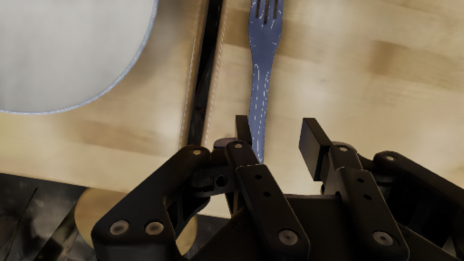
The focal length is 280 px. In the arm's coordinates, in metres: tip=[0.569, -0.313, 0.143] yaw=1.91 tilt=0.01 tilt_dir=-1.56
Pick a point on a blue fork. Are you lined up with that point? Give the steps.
Blue fork: pixel (269, 36)
Where the gripper would land: (262, 96)
Error right in the picture ~ 0.003 m
Error up in the picture ~ 0.047 m
Picture right, in the arm's axes = (cos(yaw), sin(yaw)) = (cos(1.91), sin(1.91)) = (-0.333, 0.943)
Picture up, in the arm's axes = (-sin(yaw), cos(yaw)) = (-0.943, -0.333)
Move = error right * picture right + error up * picture up = 0.003 * (-0.333, 0.943) + 0.047 * (-0.943, -0.333) = (-0.045, -0.013) m
Target = tip + move = (0.569, -0.313) + (-0.045, -0.013) = (0.524, -0.326) m
Distance to move = sqrt((-0.045)**2 + (-0.013)**2) = 0.047 m
Lined up (within 0.02 m)? 0.047 >= 0.02, so no
